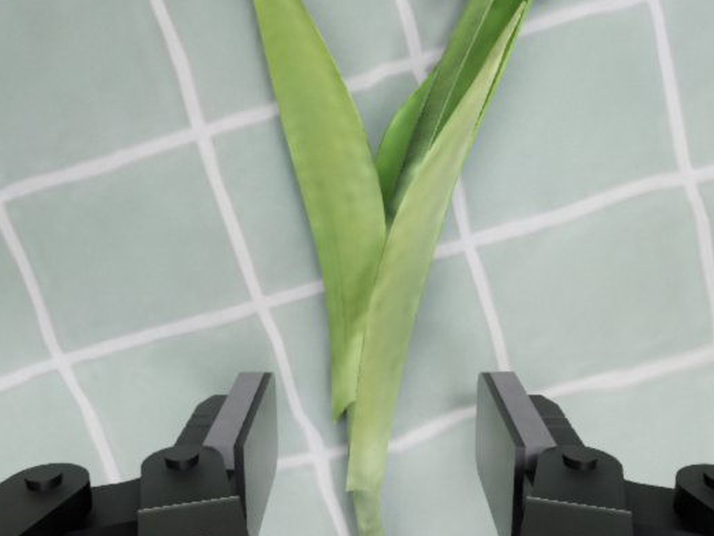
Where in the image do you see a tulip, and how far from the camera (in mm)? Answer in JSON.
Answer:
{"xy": [366, 211], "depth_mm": 148}

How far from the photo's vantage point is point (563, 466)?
0.362ft

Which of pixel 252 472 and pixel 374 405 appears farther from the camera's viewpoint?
pixel 374 405

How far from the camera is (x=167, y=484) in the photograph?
0.347ft

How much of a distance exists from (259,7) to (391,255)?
0.055 meters

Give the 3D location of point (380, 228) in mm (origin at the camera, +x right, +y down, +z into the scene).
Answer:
(5, -8, 148)

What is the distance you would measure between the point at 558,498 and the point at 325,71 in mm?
89

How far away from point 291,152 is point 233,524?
0.086m

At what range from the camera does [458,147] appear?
148 millimetres

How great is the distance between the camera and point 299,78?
150 mm

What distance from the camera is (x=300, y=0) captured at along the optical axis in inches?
5.77

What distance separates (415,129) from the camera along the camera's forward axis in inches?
5.74

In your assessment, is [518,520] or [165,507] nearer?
[165,507]

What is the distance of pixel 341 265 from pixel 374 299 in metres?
0.011

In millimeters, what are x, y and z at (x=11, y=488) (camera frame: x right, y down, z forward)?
(-48, 31, 105)

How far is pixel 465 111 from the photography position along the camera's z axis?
0.146 meters

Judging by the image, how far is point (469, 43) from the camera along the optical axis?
0.141m

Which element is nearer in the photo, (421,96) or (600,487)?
(600,487)
